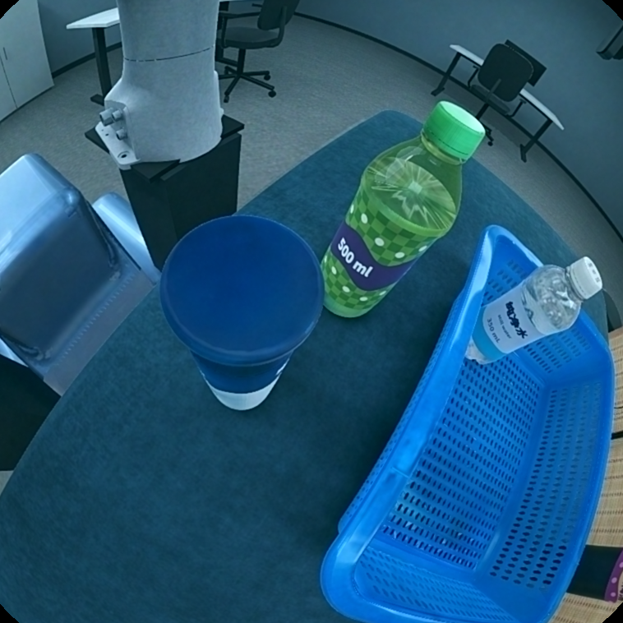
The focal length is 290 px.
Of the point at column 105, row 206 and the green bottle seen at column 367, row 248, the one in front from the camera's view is the green bottle seen at column 367, row 248.
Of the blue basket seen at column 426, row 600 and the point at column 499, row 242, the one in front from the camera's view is the blue basket seen at column 426, row 600.
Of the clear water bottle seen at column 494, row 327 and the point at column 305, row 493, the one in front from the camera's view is the point at column 305, row 493.
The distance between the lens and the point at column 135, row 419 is 0.200 m.
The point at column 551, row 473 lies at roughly 0.217 m from the camera.
